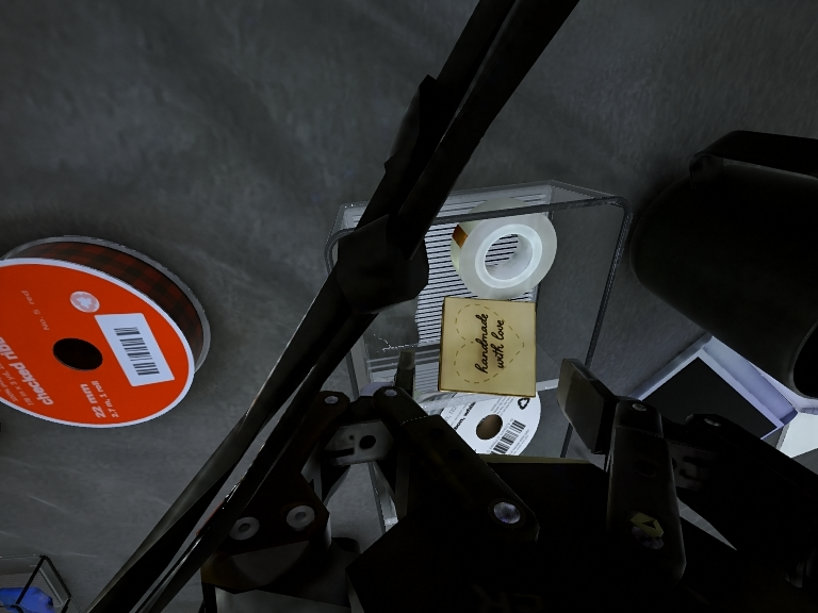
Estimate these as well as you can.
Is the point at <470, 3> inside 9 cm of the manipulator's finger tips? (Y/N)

N

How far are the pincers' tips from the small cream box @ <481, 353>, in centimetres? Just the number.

2.5

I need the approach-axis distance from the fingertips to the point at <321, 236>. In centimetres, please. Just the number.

3.5

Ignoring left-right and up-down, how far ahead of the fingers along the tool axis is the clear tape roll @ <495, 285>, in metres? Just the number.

0.039

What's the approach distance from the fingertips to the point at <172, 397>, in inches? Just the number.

0.4

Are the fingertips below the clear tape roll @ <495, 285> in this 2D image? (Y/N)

Y

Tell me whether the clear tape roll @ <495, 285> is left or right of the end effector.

right

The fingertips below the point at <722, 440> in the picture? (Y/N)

N

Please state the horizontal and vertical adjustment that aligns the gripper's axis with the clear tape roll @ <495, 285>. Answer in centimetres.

1.0 to the right and 3.1 up

